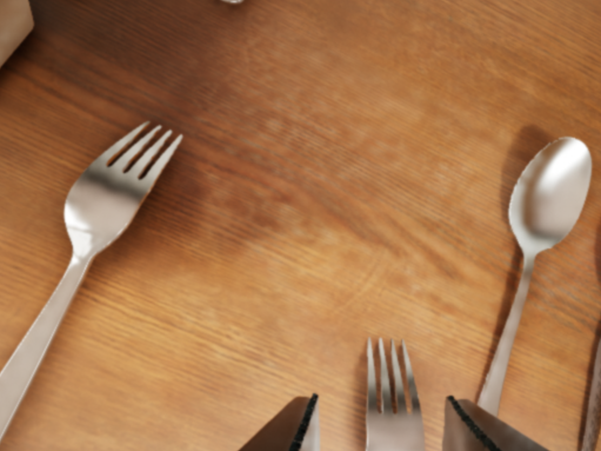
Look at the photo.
fingertip-to-silver fork at (115, 204) lateral offset:
Left by 10 centimeters
the silver fork at (115, 204) distance along gripper axis:
9 centimeters
the surface at (461, 254) z distance from camera:
21 centimeters
the surface at (101, 393) along-axis offset from the jaw tips:
7 centimeters
the surface at (101, 393) left-right relation to gripper:
Left
